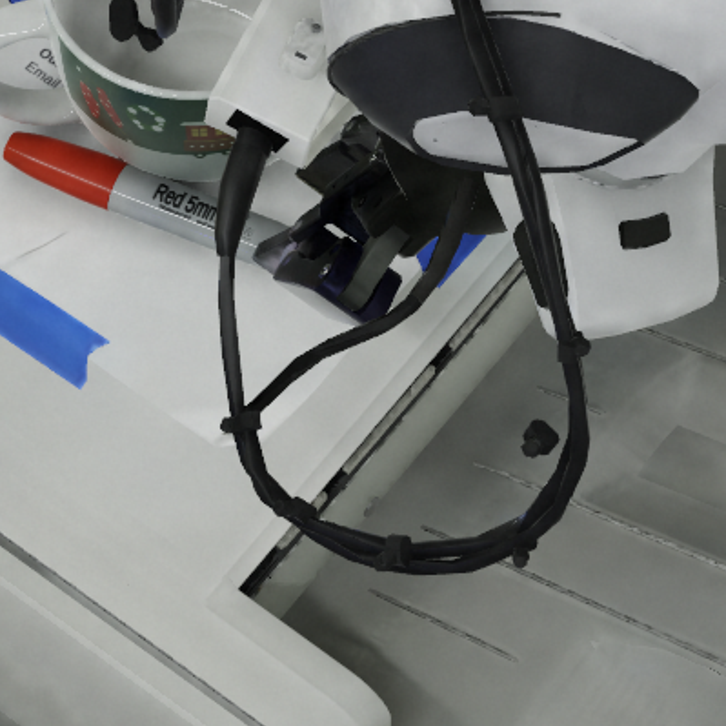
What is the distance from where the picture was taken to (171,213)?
1170mm

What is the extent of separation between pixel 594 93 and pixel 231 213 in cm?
14.8

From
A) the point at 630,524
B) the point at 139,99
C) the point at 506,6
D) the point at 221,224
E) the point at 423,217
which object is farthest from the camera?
the point at 630,524

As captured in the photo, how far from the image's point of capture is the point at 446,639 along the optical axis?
46.53 inches

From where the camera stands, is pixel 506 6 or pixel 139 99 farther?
pixel 139 99

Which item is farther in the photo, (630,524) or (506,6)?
(630,524)

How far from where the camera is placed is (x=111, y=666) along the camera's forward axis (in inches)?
43.23

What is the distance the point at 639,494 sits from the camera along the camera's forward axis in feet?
3.976

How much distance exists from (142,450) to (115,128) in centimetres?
12.8

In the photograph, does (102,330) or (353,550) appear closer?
(353,550)

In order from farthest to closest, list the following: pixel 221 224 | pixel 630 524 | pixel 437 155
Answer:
pixel 630 524 → pixel 221 224 → pixel 437 155

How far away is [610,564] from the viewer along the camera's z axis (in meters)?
1.179

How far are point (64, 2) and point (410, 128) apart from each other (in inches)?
13.88

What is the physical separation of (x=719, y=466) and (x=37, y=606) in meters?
0.296

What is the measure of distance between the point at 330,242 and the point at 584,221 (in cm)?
16.7

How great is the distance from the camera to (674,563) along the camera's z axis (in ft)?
3.834

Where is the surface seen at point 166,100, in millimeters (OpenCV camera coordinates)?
(-75, -100, 1112)

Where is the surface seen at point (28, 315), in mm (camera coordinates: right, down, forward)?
(-135, -19, 1166)

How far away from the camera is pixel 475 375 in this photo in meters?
1.274

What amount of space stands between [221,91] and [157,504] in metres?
0.237

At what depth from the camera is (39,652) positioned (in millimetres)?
1112

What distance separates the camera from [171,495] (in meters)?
1.129

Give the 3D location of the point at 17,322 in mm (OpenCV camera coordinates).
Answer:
(-139, -16, 1164)
